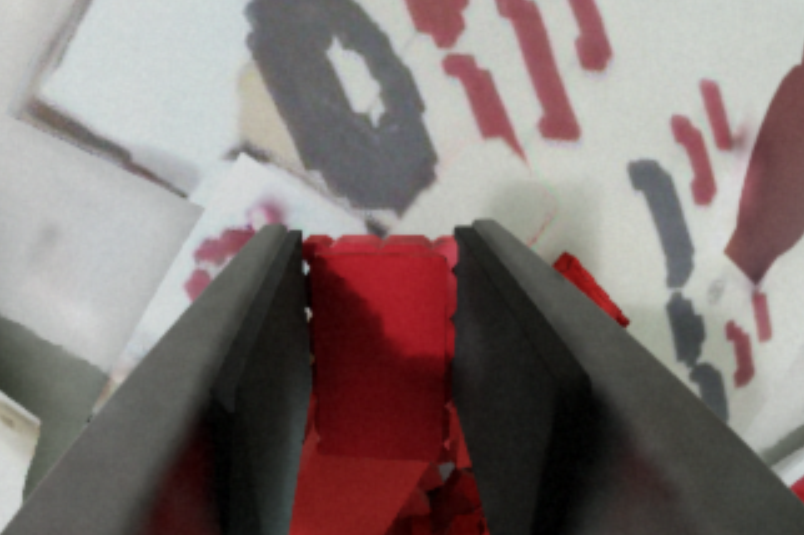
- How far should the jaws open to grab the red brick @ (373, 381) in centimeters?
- 2.3 centimetres.
